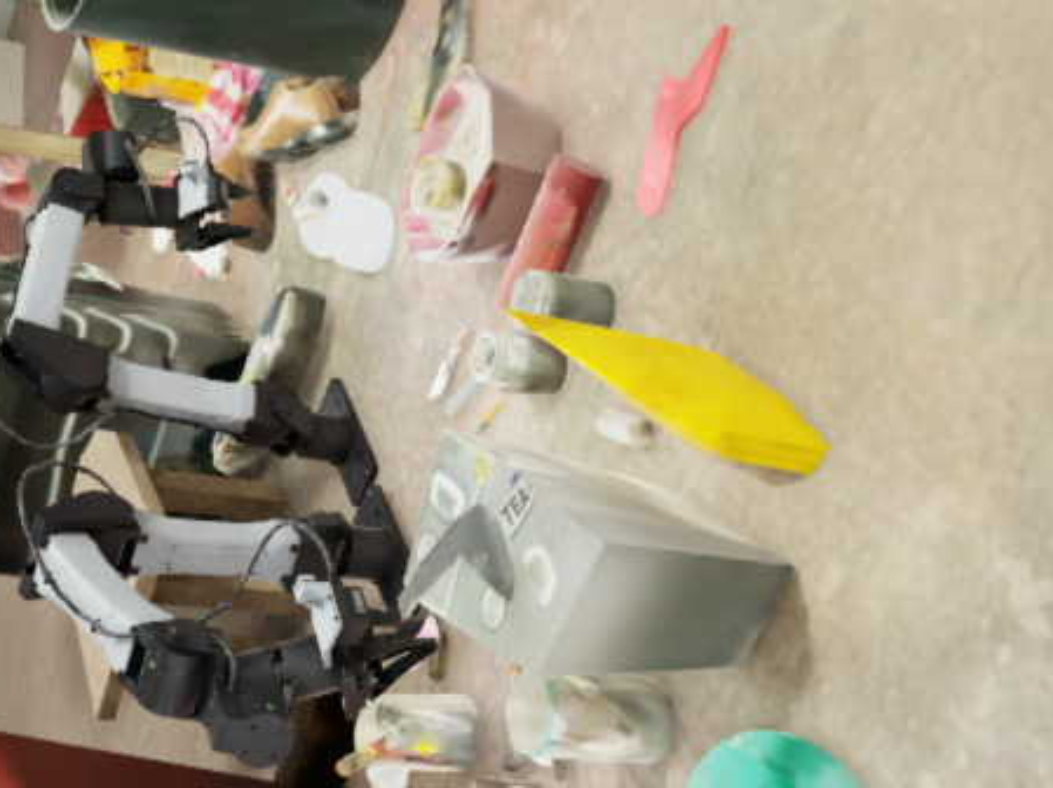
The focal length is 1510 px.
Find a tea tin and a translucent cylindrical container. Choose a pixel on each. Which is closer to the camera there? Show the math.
Tea tin: pixel (624, 585), depth ≈ 113.7 cm
Translucent cylindrical container: pixel (575, 718), depth ≈ 127.8 cm
Comparison: 113.7 < 127.8
Closer to the camera: tea tin
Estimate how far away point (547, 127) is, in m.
1.635
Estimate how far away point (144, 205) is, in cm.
197.7
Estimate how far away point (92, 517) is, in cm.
156.9
